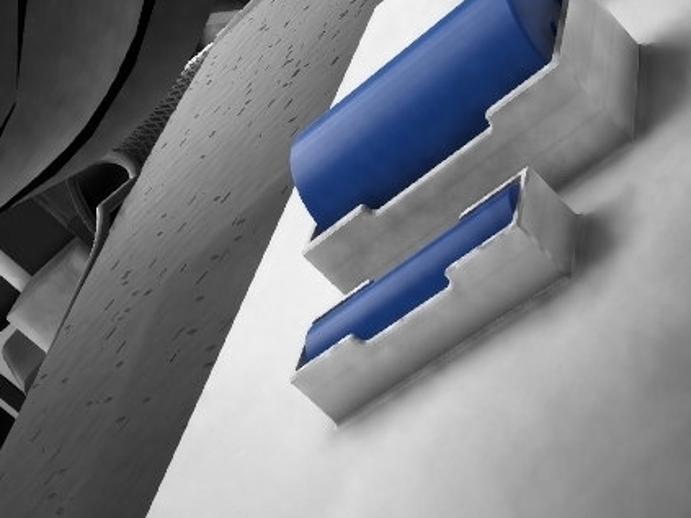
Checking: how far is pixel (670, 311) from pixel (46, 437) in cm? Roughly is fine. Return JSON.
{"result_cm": 29}
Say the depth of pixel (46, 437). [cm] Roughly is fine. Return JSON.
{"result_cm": 44}
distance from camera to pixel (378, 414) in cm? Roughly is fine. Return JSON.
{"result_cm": 24}
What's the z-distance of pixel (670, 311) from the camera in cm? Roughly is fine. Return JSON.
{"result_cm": 19}
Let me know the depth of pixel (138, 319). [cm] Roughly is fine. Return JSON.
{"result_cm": 46}
